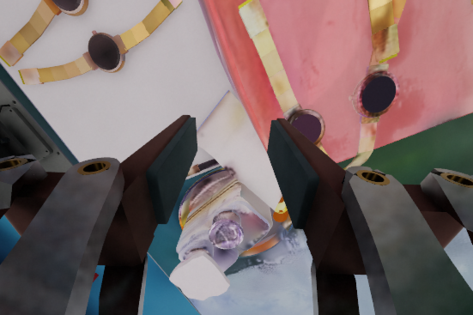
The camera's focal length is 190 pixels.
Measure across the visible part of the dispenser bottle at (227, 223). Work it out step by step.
True size ≈ 12.3 cm
Endpoints: (183, 262), (258, 197)
Size in pixels = √((258 - 183)² + (262 - 197)²) = 99 px
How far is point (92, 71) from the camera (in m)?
0.23
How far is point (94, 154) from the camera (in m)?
0.27
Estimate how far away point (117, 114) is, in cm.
24.9
